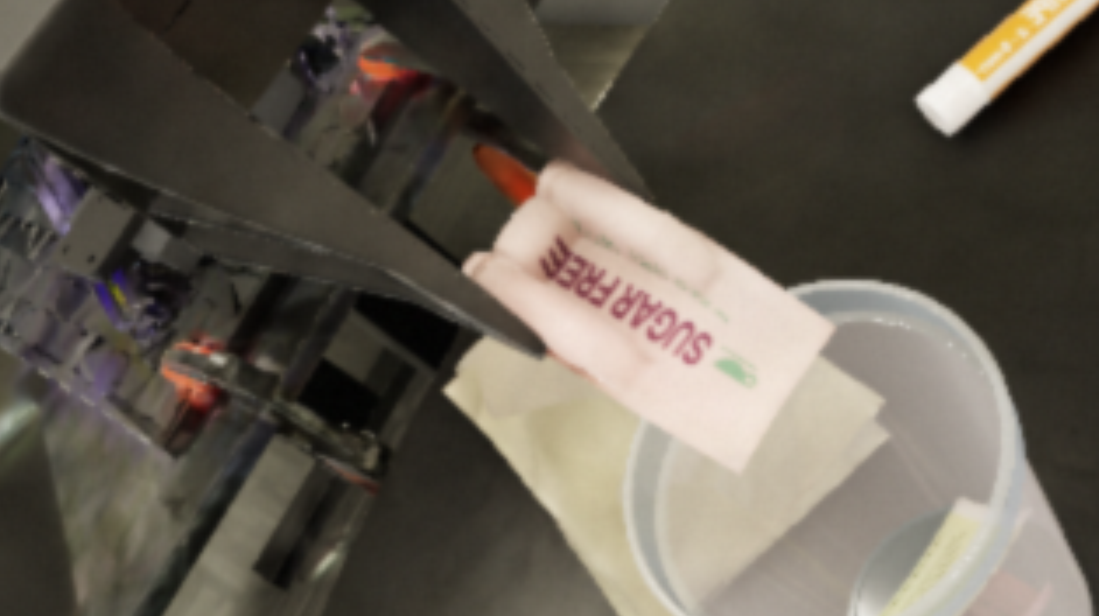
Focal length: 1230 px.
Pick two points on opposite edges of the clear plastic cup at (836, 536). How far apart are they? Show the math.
Actual span ≈ 8.6 cm
Edge pixels: (665, 607), (1025, 459)
Span in pixels = sqrt((1025 - 665)^2 + (607 - 459)^2) = 389 px
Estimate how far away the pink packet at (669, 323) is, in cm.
23.7
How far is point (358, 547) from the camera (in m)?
0.514
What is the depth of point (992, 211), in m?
0.413
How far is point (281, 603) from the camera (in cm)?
202.6
